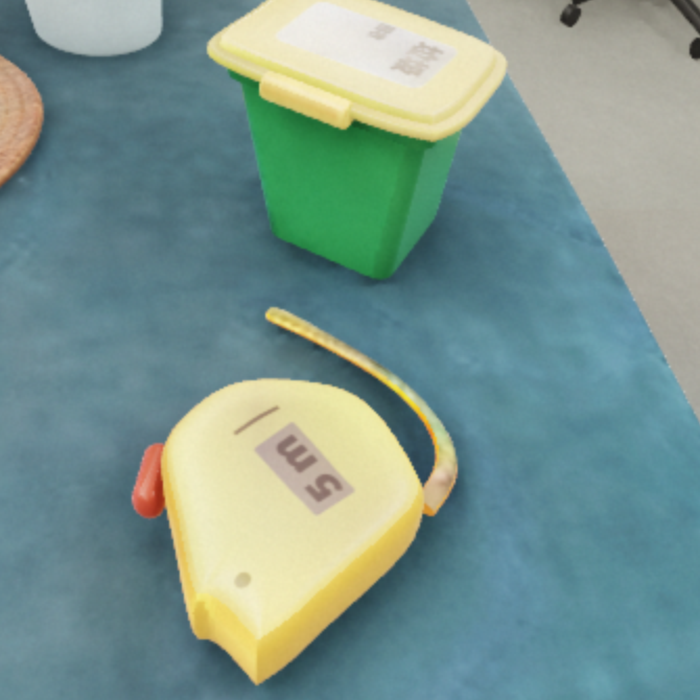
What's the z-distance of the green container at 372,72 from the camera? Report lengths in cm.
25.8 cm.

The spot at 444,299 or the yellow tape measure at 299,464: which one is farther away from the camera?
The spot at 444,299.

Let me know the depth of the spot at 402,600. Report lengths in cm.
21.9 cm.

